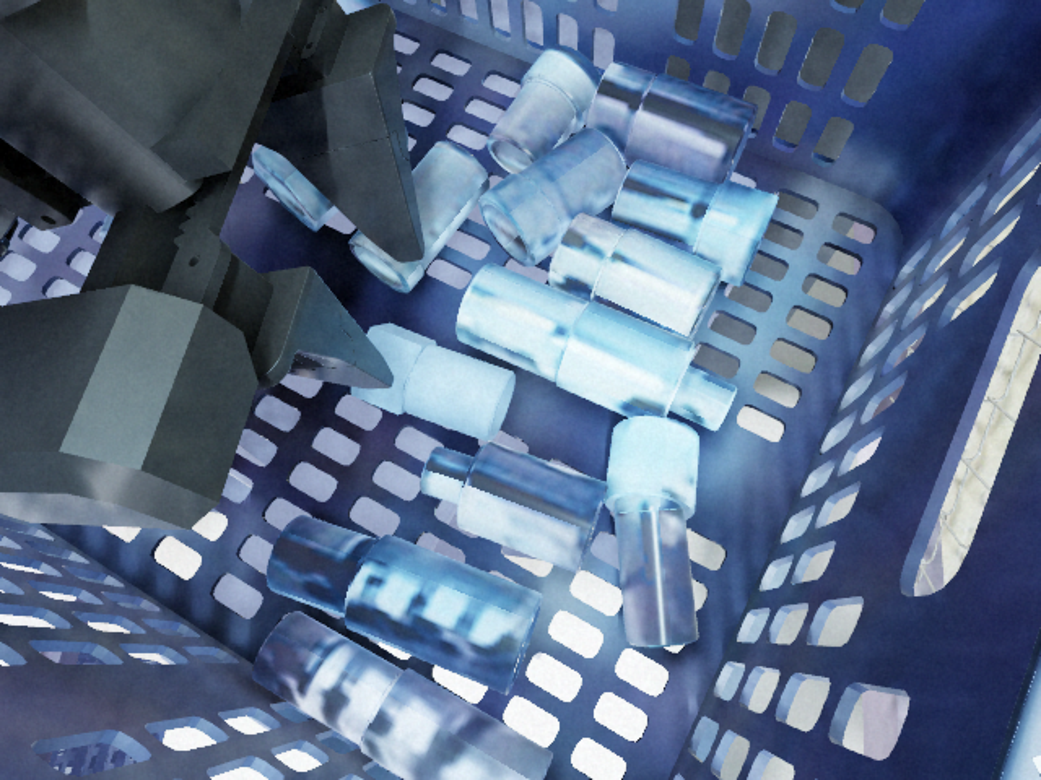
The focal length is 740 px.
The real width of the pipe fitting at (643, 385) is roughly 0.03 m.
Going straight from the pipe fitting at (643, 385) to the grey blue pipe fitting at (409, 355) covers 0.08 m.
The range from the camera to the pipe fitting at (643, 385) is 0.26 m.
